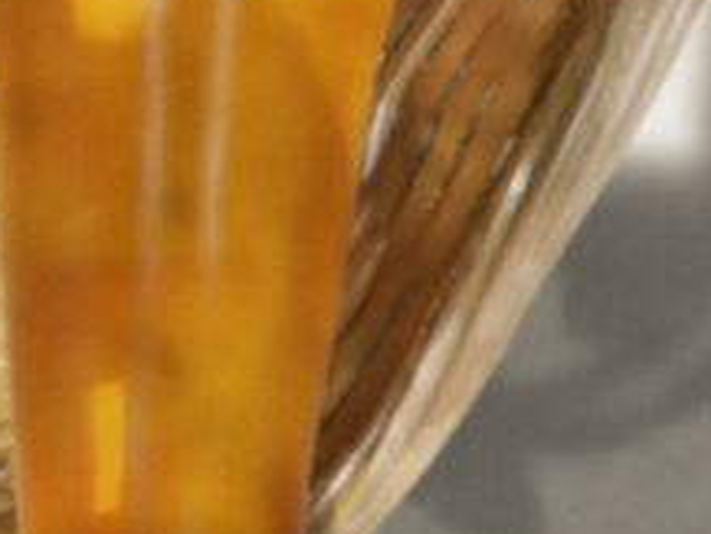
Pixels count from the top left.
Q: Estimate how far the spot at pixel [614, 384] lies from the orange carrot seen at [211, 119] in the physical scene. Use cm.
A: 10.1 centimeters
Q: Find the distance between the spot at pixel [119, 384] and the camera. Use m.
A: 0.131 meters
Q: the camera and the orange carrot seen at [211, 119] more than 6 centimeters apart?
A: yes
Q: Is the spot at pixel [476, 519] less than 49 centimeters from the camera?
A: yes
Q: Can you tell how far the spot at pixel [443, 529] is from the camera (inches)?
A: 8.8 inches
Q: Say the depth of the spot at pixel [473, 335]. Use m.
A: 0.143 meters
